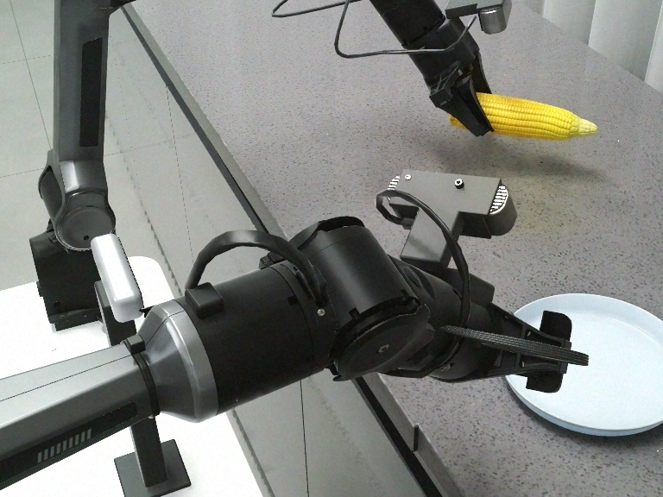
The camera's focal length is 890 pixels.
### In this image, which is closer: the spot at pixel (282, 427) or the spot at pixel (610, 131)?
spot at pixel (610, 131)

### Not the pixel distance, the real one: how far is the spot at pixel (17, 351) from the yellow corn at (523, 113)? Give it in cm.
61.6

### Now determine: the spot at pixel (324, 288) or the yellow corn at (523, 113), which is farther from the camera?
yellow corn at (523, 113)

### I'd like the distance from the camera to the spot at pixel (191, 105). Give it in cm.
124.3

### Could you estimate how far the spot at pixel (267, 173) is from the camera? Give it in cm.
105.6

